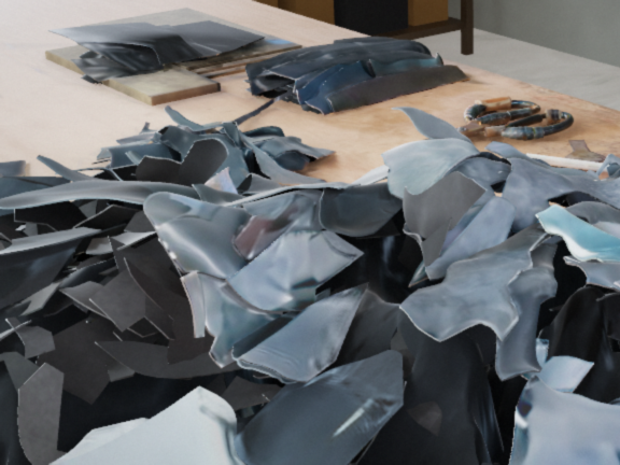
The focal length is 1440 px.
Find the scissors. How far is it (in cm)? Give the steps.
Location: (476, 129)
Opposite edges: (463, 115), (573, 122)
Size in pixels = sqrt((573 - 463)^2 + (122 - 115)^2) = 110 px
Real size ≈ 12.5 cm
Distance from the camera = focal length * real size / size in pixels = 1440 * 12.5 / 110 = 163.6 cm
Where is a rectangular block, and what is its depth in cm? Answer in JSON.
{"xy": [164, 82], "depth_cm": 178.9}
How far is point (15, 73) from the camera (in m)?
1.885
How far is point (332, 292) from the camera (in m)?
1.045
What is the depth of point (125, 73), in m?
1.818
